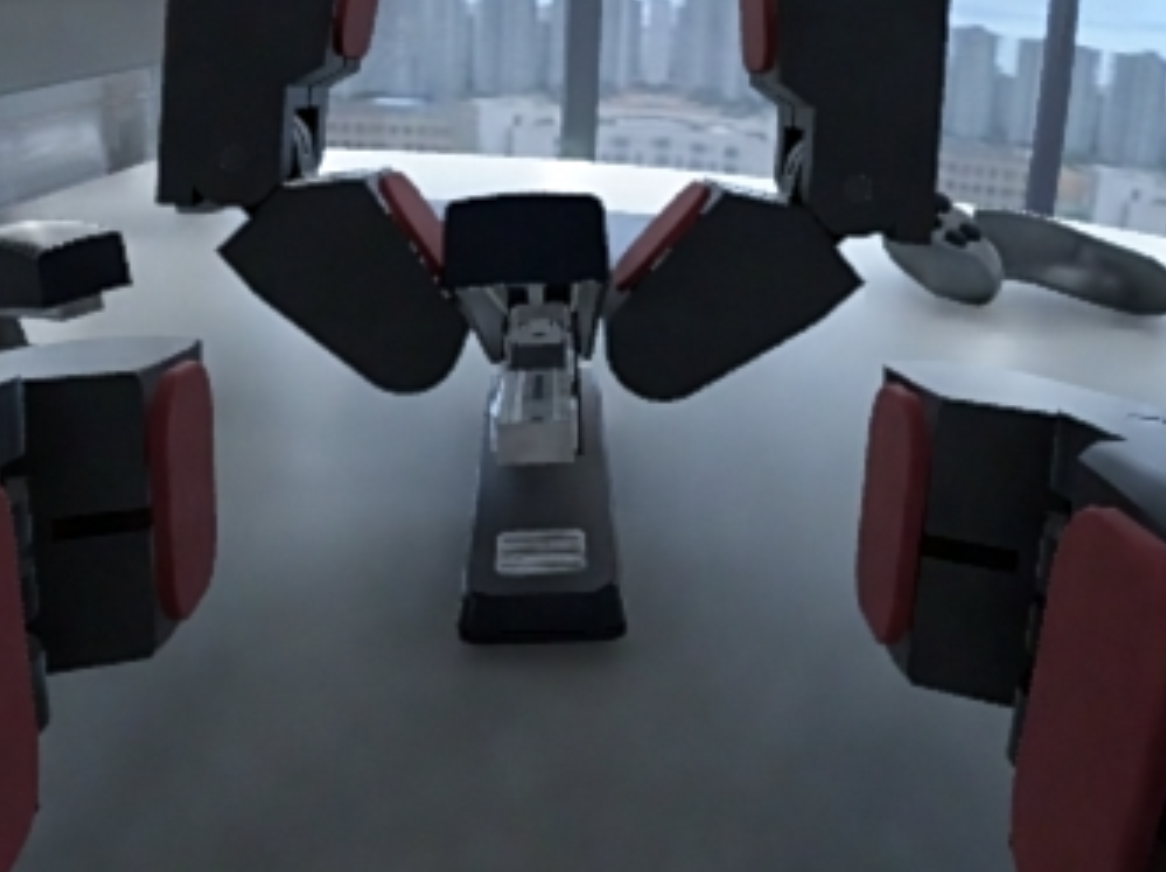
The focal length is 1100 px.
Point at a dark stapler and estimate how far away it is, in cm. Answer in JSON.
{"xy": [523, 274], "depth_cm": 18.1}
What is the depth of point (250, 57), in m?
0.208
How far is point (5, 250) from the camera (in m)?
0.264
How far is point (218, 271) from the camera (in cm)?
43.7
